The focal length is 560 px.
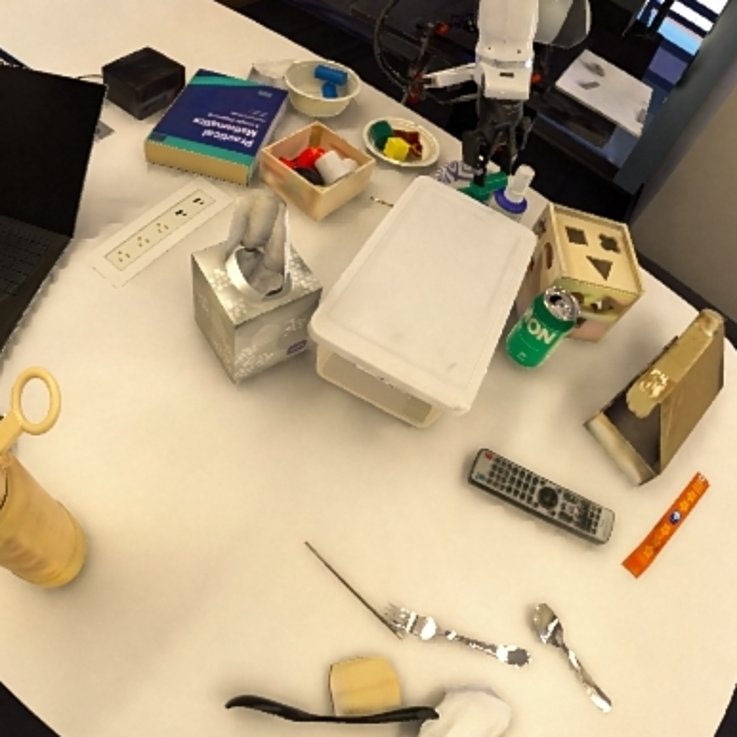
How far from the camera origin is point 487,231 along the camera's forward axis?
2.404 feet

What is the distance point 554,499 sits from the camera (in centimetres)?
66.0

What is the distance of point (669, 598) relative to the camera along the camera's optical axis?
63.6 centimetres

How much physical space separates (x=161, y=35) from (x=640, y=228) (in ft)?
5.98

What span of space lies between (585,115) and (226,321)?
0.80 meters

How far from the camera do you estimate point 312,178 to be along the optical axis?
81.6 centimetres

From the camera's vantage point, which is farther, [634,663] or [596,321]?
[596,321]

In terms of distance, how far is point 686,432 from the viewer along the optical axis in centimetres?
71.7

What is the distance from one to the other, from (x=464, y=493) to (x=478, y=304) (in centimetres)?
23.1

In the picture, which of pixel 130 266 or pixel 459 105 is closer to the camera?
pixel 130 266

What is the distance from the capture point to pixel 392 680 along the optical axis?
0.53 m

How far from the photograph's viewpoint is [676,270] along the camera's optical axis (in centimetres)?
199.2

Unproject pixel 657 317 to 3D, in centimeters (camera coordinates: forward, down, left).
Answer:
(90.6, -8.1, -51.6)

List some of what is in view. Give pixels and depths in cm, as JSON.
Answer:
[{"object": "brown cardboard package", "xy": [694, 382], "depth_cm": 69.7}, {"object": "black electronic box", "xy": [128, 77], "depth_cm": 82.6}, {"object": "blue book", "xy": [231, 113], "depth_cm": 86.4}, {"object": "tissue box", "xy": [245, 333], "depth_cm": 59.0}]

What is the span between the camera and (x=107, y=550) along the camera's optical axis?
0.54 meters

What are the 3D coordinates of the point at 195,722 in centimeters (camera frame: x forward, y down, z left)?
(47.2, 35.8, 17.9)

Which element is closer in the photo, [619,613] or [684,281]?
[619,613]

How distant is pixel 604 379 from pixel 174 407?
24.12 inches
